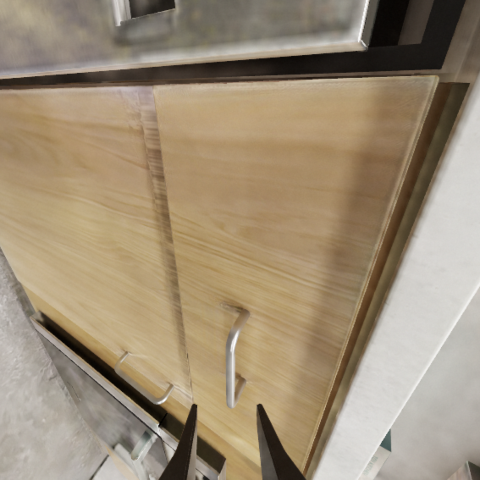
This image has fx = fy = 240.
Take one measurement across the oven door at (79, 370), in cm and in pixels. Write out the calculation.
Physical size ≈ 47.2 cm
Endpoints: (30, 320), (166, 459)
Apparent size = √((166 − 30)² + (459 − 320)²) = 194 px
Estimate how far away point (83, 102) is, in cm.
21.7
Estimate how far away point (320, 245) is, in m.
0.147
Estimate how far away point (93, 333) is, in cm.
48.4
